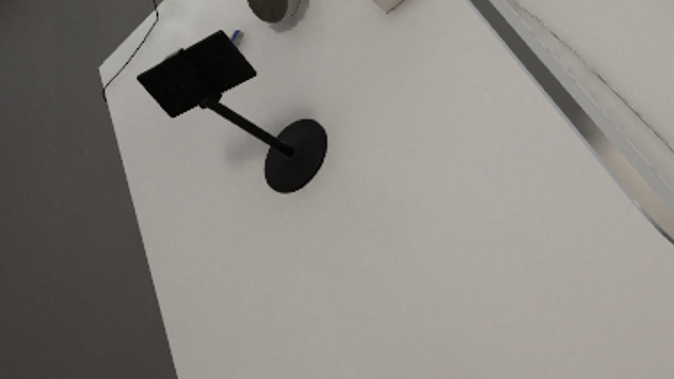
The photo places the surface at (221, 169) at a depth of five feet.
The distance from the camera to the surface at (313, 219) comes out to four feet.
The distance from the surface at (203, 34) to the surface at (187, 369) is two feet.
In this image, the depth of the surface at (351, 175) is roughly four feet.
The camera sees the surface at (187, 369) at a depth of four feet.
